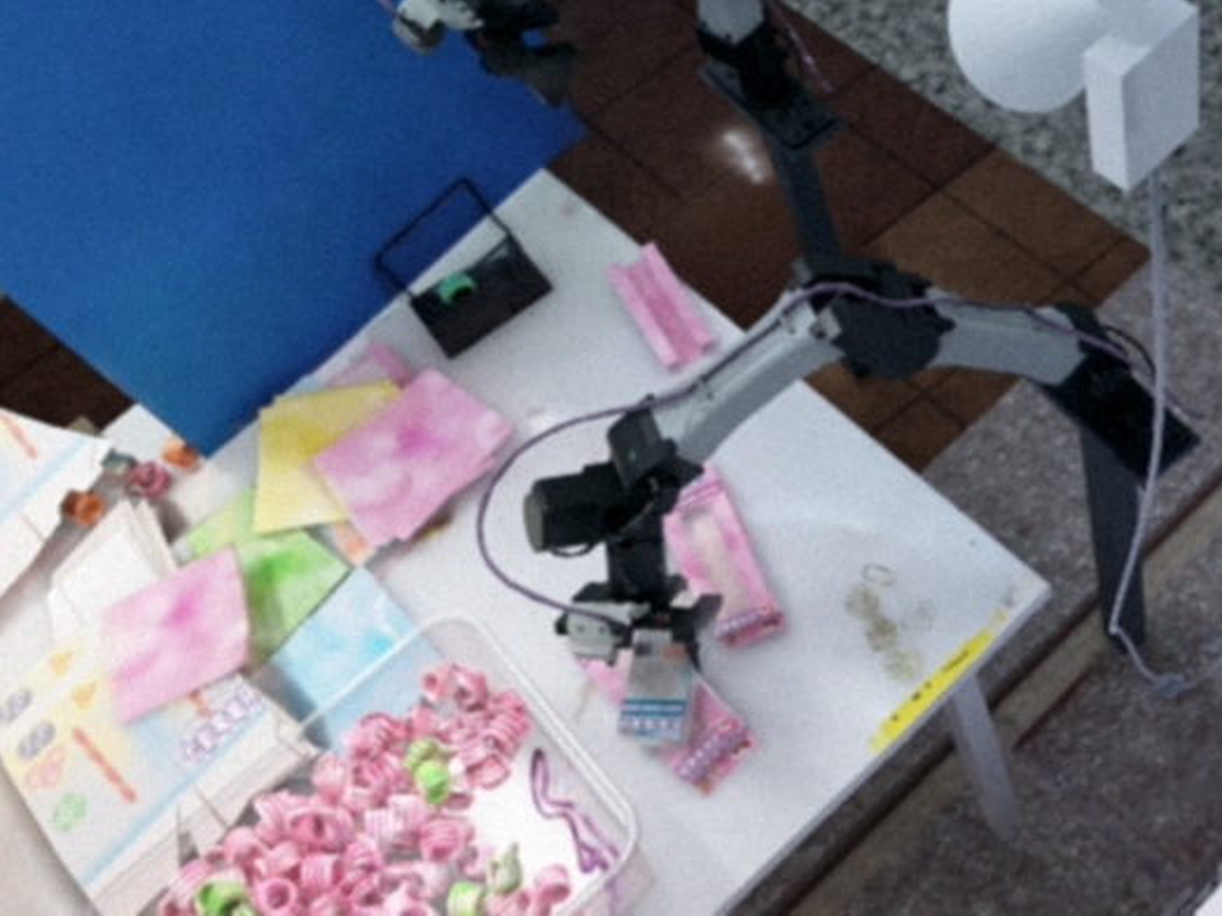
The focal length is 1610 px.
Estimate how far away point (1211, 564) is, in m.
2.29
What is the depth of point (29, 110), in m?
1.52
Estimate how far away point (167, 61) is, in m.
1.59
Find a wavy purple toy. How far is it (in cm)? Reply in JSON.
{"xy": [606, 842], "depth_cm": 155.8}
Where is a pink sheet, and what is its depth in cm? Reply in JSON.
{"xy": [197, 646], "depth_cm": 172.0}
